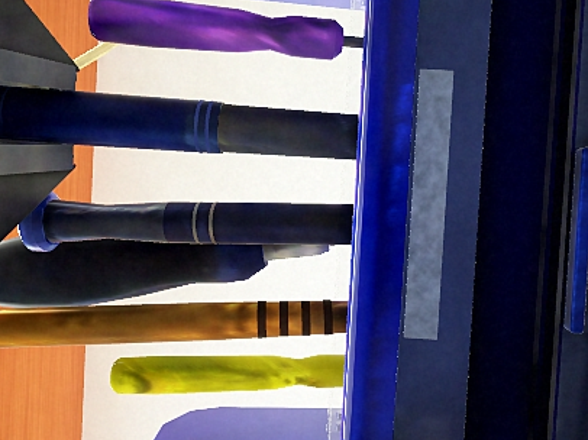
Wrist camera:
What's the hand-relative offset to the small yellow handled screwdriver at x=215, y=374? Reply in plain English.

4.3 cm to the right, 6.8 cm down and 1.4 cm forward, relative to the hand.

